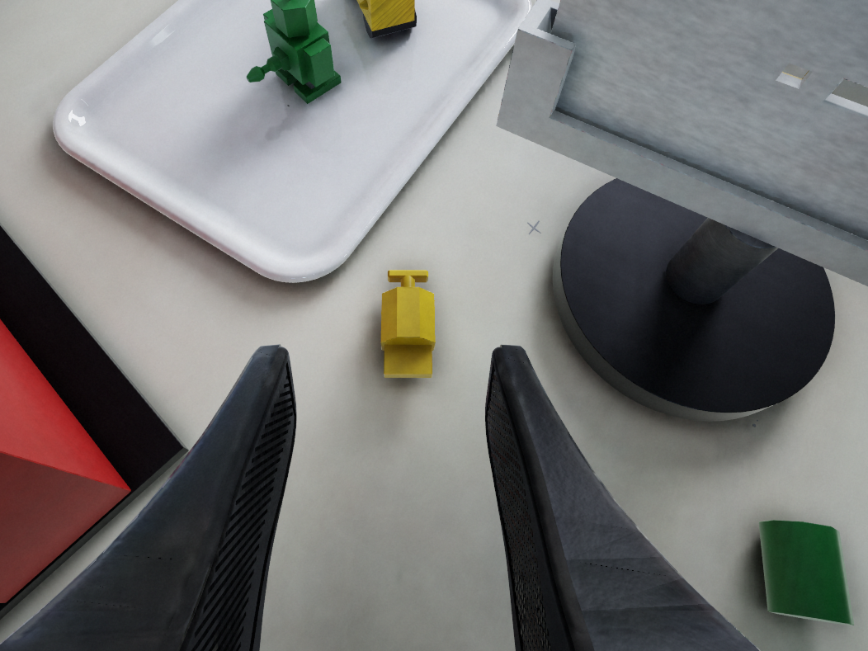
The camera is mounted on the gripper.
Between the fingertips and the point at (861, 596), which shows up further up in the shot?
The fingertips.

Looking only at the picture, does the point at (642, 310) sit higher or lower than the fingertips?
Higher.

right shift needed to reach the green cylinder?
Yes.

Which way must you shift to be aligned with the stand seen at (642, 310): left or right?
right

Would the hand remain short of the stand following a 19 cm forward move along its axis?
No.

